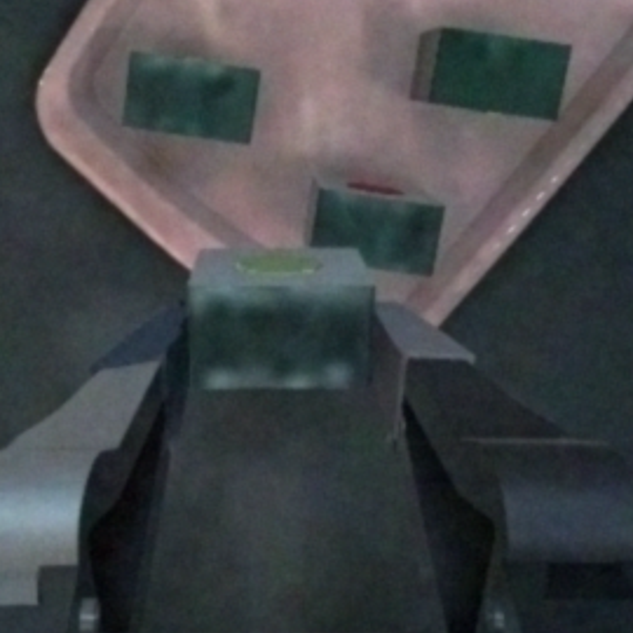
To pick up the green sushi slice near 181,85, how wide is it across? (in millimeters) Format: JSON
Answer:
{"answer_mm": 21}
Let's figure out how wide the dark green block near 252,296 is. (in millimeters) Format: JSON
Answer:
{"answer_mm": 36}
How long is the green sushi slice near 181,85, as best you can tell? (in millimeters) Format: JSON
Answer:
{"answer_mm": 36}
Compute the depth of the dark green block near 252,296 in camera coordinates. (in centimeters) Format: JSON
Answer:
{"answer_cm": 17.0}
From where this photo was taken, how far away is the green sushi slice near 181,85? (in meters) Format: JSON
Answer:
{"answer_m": 0.243}
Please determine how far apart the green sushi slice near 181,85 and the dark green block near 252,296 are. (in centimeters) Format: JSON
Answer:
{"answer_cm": 9.4}
